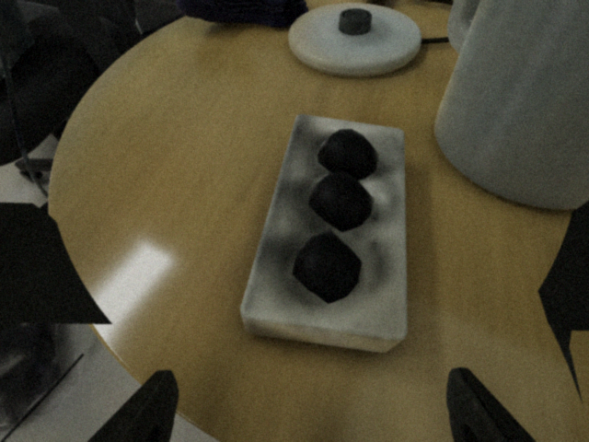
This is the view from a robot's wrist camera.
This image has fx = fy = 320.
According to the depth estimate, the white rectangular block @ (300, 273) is 0.16 m from the camera.
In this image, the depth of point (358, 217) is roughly 0.18 m.
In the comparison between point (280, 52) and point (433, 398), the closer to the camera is point (433, 398).
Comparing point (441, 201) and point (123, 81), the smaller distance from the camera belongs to point (441, 201).
